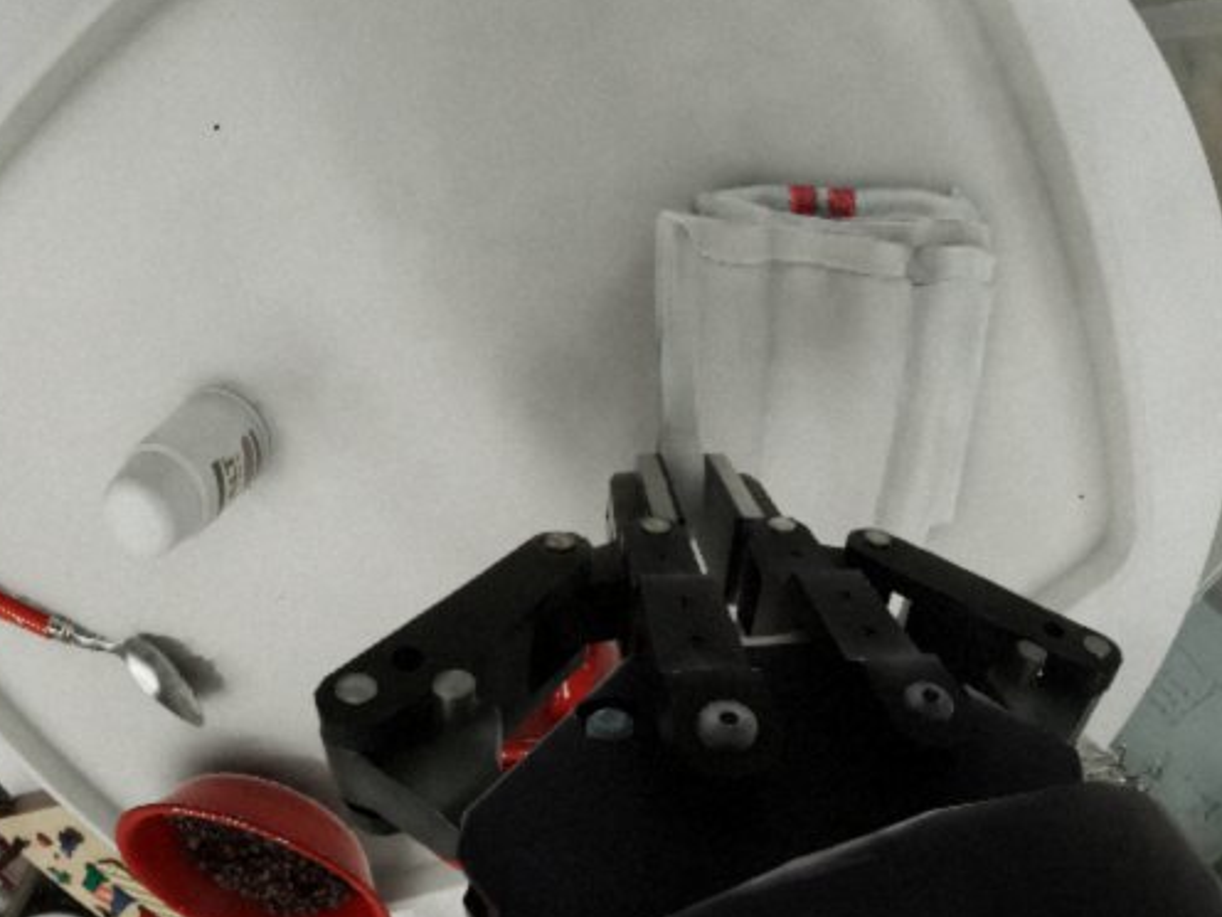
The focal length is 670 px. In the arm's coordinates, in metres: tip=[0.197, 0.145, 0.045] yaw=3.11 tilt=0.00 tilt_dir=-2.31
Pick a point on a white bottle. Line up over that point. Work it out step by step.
White bottle: pixel (200, 481)
Where the gripper would land: (638, 399)
Error right in the image: about -0.144 m
Error up in the image: about -0.014 m
Image right, in the arm's axes = (cos(yaw), sin(yaw)) = (cos(3.11), sin(3.11)) = (-1.000, 0.032)
Image up, in the arm's axes = (-sin(yaw), cos(yaw)) = (-0.032, -1.000)
Move = error right * image right + error up * image up = -0.144 * (-1.000, 0.032) + (-0.014) * (-0.032, -1.000) = (0.144, 0.009) m
Target = tip + move = (0.197, 0.145) + (0.144, 0.009) = (0.341, 0.154) m
Distance to move = sqrt(0.144^2 + 0.009^2) = 0.144 m
Already lined up (within 0.02 m)? 0.144 >= 0.02, so no
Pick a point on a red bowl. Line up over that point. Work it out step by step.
Red bowl: pixel (282, 807)
Where the gripper would land: (638, 399)
Error right in the image: about -0.163 m
Error up in the image: about -0.209 m
Image right, in the arm's axes = (cos(yaw), sin(yaw)) = (cos(3.11), sin(3.11)) = (-1.000, 0.032)
Image up, in the arm's axes = (-sin(yaw), cos(yaw)) = (-0.032, -1.000)
Move = error right * image right + error up * image up = -0.163 * (-1.000, 0.032) + (-0.209) * (-0.032, -1.000) = (0.170, 0.204) m
Target = tip + move = (0.197, 0.145) + (0.170, 0.204) = (0.367, 0.349) m
Distance to move = sqrt(0.170^2 + 0.204^2) = 0.266 m
Already lined up (within 0.02 m)? 0.266 >= 0.02, so no
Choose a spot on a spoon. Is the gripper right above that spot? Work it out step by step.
Spoon: pixel (156, 674)
Where the gripper would land: (638, 399)
Error right in the image: about -0.230 m
Error up in the image: about -0.150 m
Image right, in the arm's axes = (cos(yaw), sin(yaw)) = (cos(3.11), sin(3.11)) = (-1.000, 0.032)
Image up, in the arm's axes = (-sin(yaw), cos(yaw)) = (-0.032, -1.000)
Move = error right * image right + error up * image up = -0.230 * (-1.000, 0.032) + (-0.150) * (-0.032, -1.000) = (0.235, 0.143) m
Target = tip + move = (0.197, 0.145) + (0.235, 0.143) = (0.432, 0.288) m
Distance to move = sqrt(0.235^2 + 0.143^2) = 0.275 m
Lined up (within 0.02 m)? 0.275 >= 0.02, so no
